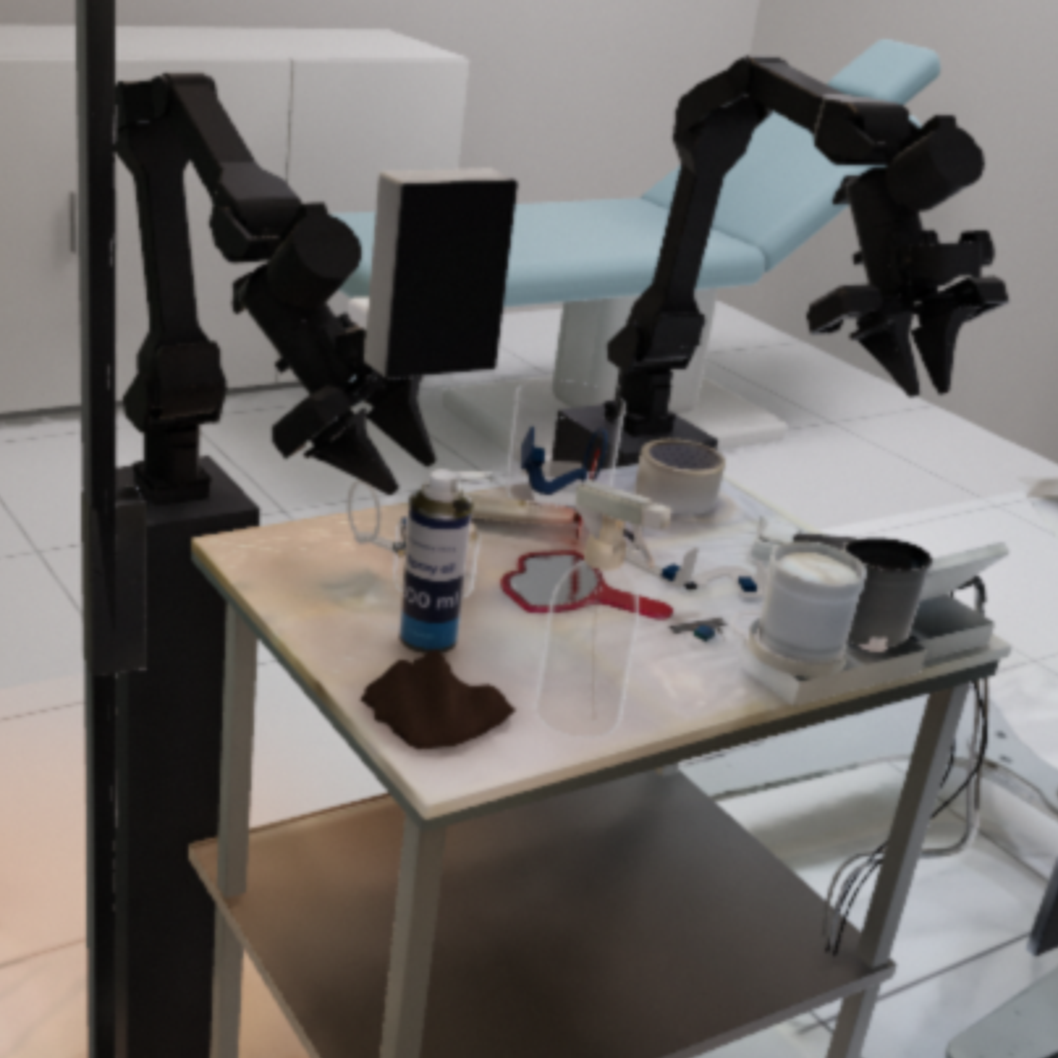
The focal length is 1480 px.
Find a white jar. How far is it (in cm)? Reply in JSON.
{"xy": [823, 614], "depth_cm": 122.6}
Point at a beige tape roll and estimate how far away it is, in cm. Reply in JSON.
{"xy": [684, 488], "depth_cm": 156.7}
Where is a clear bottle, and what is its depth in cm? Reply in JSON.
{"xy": [601, 645], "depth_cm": 113.9}
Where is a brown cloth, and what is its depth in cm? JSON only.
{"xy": [451, 718], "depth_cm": 115.5}
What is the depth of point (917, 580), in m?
1.265
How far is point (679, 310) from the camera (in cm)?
170.4
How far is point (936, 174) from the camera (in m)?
1.267
